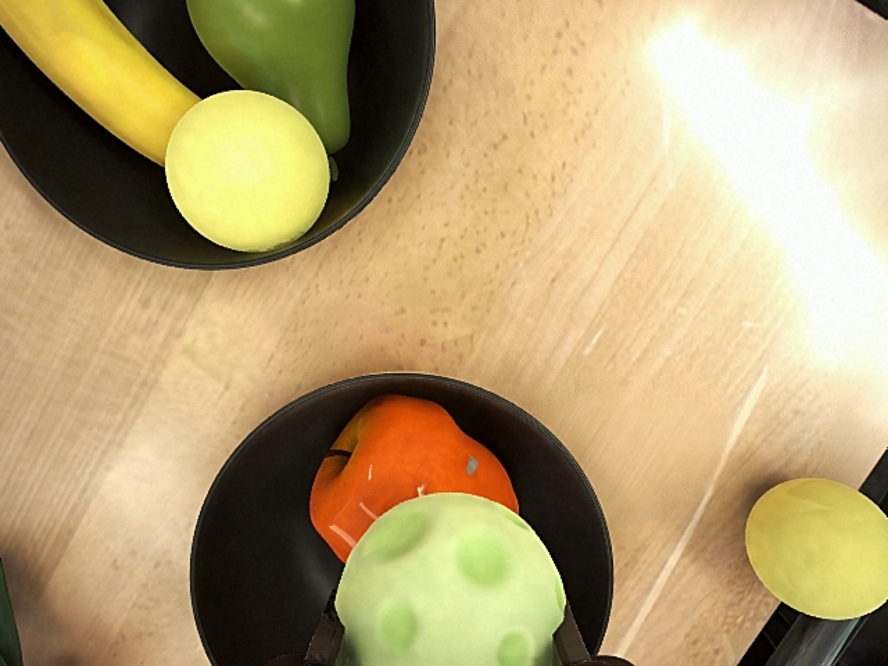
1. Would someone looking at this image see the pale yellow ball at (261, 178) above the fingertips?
yes
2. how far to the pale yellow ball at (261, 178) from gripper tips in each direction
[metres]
0.06 metres left, 0.13 metres up, 0.04 metres forward
